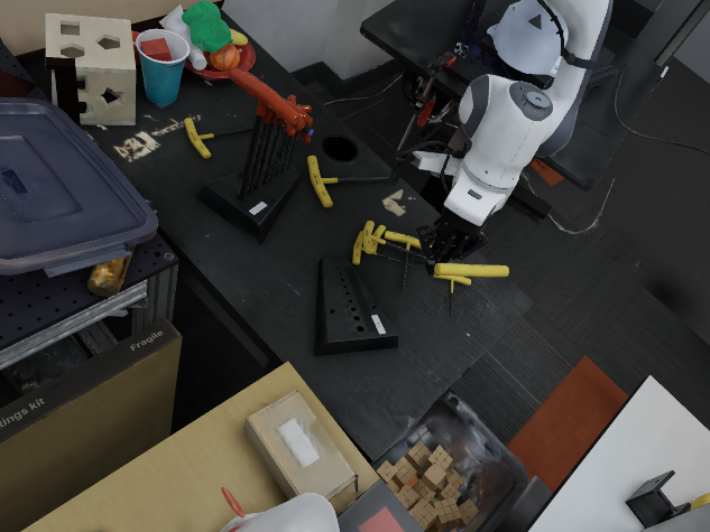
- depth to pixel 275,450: 909mm
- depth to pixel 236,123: 1341mm
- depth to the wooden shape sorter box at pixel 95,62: 1135mm
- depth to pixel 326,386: 1060mm
